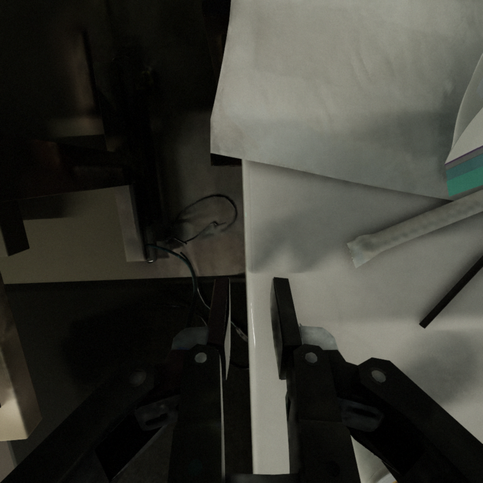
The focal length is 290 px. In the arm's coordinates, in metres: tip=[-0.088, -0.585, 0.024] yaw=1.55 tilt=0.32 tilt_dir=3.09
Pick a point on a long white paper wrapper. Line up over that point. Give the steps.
Long white paper wrapper: pixel (364, 250)
Where the gripper would land: (249, 277)
Error right in the picture ≈ 0.057 m
Error up in the picture ≈ 0.016 m
Picture right, in the arm's axes = (cos(yaw), sin(yaw)) = (cos(1.55), sin(1.55)) = (0.021, 1.000)
Picture up, in the arm's axes = (-sin(yaw), cos(yaw)) = (-1.000, 0.021)
Move = error right · picture right + error up · picture up = 0.057 · (0.021, 1.000) + 0.016 · (-1.000, 0.021) = (-0.015, 0.057) m
New position = tip + move = (-0.088, -0.585) + (-0.015, 0.057) = (-0.103, -0.528) m
Distance to move = √((-0.015)² + 0.057²) = 0.059 m
Lined up before the move (within 0.02 m)? 0.059 ≥ 0.02, so no
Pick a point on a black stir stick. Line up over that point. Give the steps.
Black stir stick: pixel (466, 279)
Where the gripper would land: (249, 277)
Error right in the picture ≈ 0.110 m
Error up in the picture ≈ 0.001 m
Picture right, in the arm's axes = (cos(yaw), sin(yaw)) = (cos(1.55), sin(1.55)) = (0.021, 1.000)
Picture up, in the arm's axes = (-sin(yaw), cos(yaw)) = (-1.000, 0.021)
Move = error right · picture right + error up · picture up = 0.110 · (0.021, 1.000) + 0.001 · (-1.000, 0.021) = (0.001, 0.110) m
New position = tip + move = (-0.088, -0.585) + (0.001, 0.110) = (-0.087, -0.475) m
Distance to move = √(0.001² + 0.110²) = 0.110 m
Lined up before the move (within 0.02 m)? 0.110 ≥ 0.02, so no
